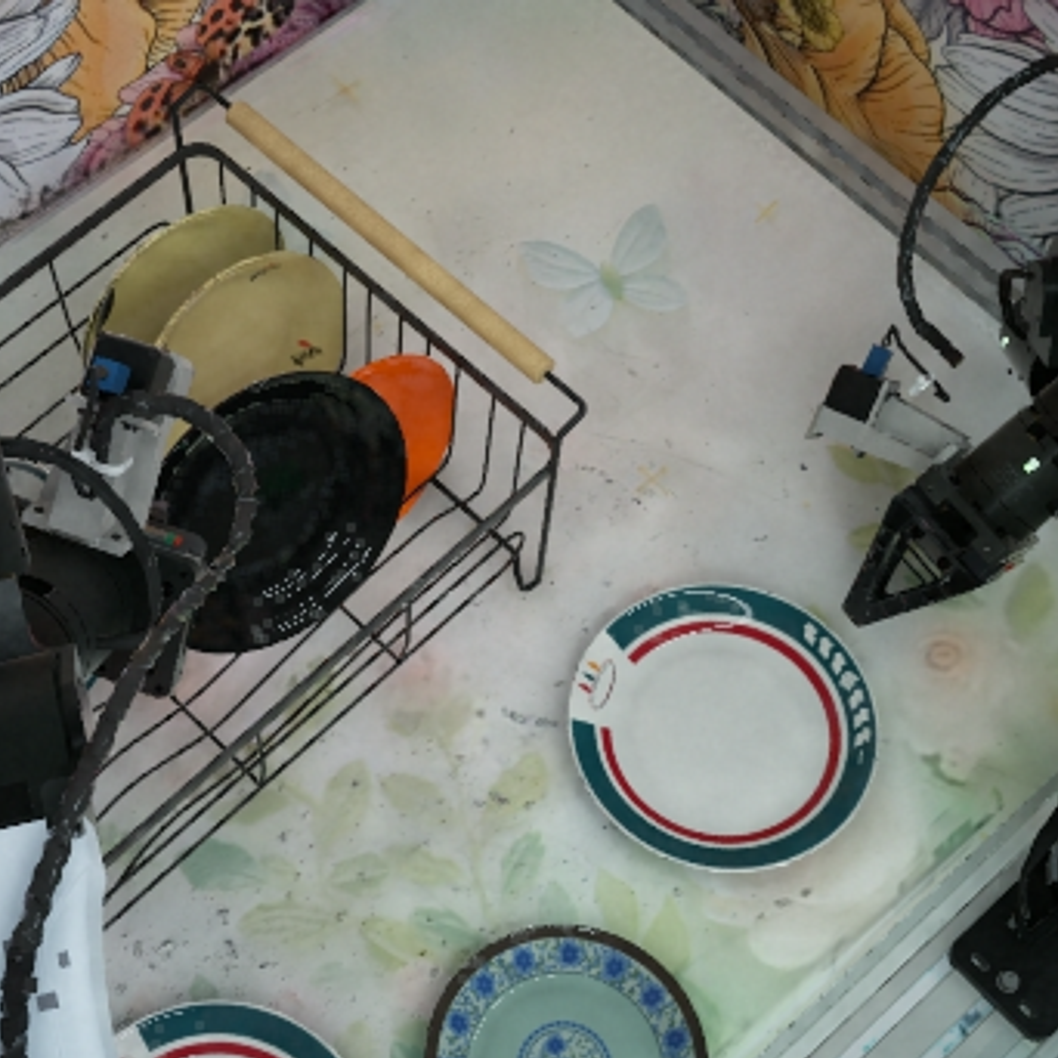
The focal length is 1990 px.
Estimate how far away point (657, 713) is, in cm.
117.2
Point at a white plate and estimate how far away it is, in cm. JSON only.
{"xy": [688, 747], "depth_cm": 116.2}
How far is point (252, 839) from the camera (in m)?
1.15
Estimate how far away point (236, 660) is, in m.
1.20
